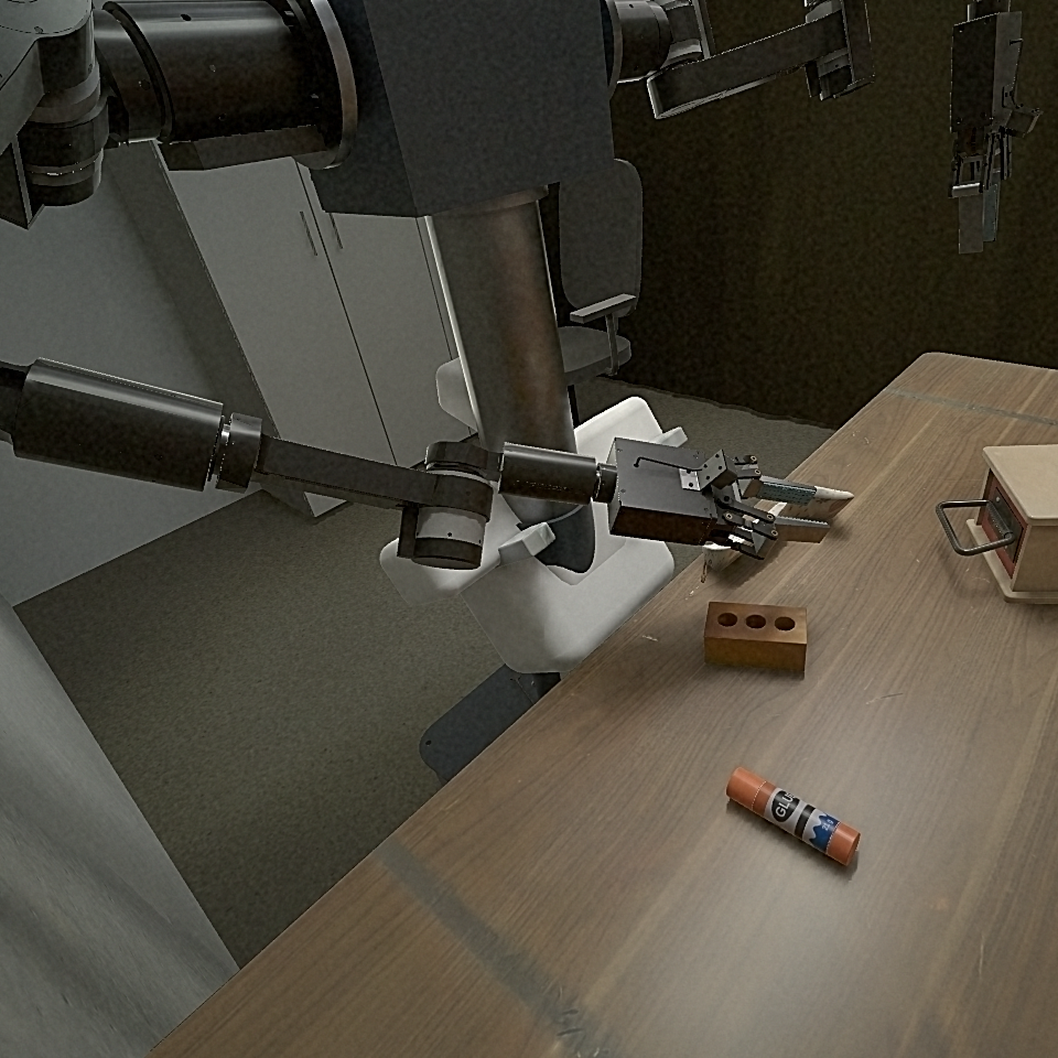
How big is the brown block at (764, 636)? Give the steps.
True size ≈ 9.9 cm
Endpoints: (704, 632), (806, 639)
Size in pixels = √((806 - 704)² + (639 - 632)²) = 102 px
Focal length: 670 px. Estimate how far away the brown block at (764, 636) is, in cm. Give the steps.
Distance = focal length × true size / size in pixels = 670 × 9.9 / 102 = 65.0 cm
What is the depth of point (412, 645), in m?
2.035
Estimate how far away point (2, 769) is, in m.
0.792
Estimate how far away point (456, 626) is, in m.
2.087
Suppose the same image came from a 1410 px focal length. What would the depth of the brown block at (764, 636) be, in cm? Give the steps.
Distance = focal length × true size / size in pixels = 1410 × 9.9 / 102 = 136.9 cm
